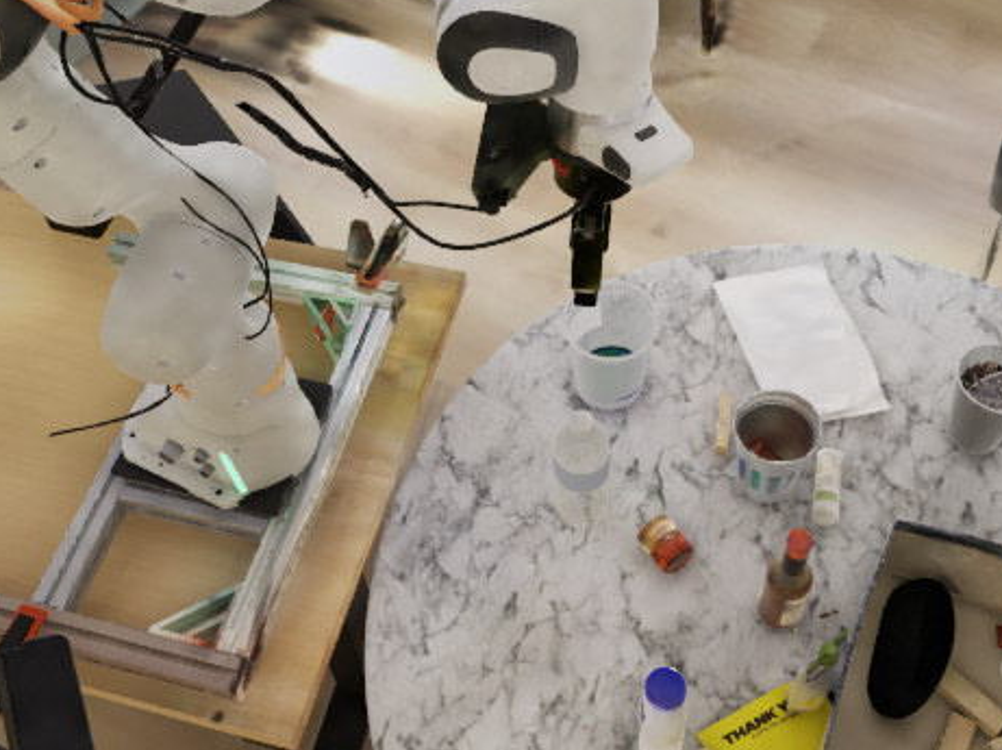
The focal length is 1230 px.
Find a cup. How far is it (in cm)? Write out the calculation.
Position in the image: (794, 420)
Edges: (777, 389), (777, 501)
Apparent span = 501 − 389 = 112 px
True span ≈ 13.5 cm
Depth = focal length × true span / apparent span = 1230 × 13.5 / 112 = 148.3 cm
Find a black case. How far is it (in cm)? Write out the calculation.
Position in the image: (896, 690)
Edges: (895, 719), (930, 578)
Apparent span = √((930 − 895)² + (719 − 578)²) = 145 px
True span ≈ 15.6 cm
Depth = focal length × true span / apparent span = 1230 × 15.6 / 145 = 132.3 cm
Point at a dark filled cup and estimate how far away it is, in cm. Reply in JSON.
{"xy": [994, 411], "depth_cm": 138.0}
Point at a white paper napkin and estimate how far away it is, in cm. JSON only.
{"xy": [783, 327], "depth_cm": 160.2}
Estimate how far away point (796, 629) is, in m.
1.351
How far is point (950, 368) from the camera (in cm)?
155.5
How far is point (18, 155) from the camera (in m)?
1.004
